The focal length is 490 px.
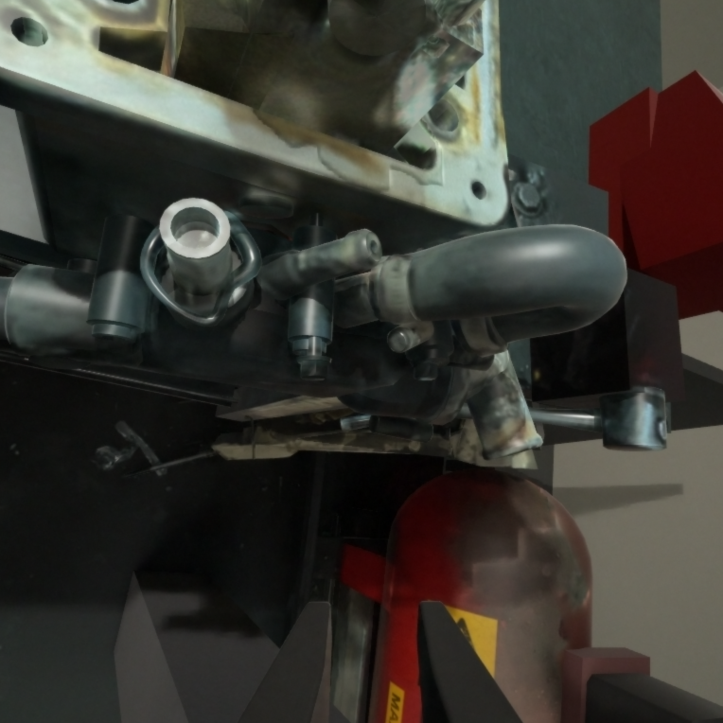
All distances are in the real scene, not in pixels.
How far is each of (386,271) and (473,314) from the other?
0.028 m

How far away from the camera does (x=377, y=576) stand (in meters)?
0.867

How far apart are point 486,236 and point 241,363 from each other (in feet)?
0.270

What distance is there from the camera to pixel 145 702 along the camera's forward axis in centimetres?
56.0

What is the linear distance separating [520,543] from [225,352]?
0.683 metres

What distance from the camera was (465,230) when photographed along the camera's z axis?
0.153 metres

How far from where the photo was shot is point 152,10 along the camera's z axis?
0.110 metres

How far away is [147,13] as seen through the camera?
10.9 cm

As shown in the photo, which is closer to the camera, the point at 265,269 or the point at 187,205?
the point at 187,205

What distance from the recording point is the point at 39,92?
0.100m

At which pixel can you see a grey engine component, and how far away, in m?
(163, 290), 0.128 m

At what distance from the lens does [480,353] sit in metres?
0.170

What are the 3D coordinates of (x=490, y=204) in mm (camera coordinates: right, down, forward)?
(40, -49, 152)

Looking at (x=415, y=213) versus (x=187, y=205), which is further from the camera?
(x=415, y=213)

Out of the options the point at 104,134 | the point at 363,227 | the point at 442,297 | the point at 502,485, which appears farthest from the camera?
the point at 502,485

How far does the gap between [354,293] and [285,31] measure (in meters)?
0.070

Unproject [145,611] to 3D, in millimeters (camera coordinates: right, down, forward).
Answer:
(-313, 362, 707)

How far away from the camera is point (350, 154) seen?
0.425 ft
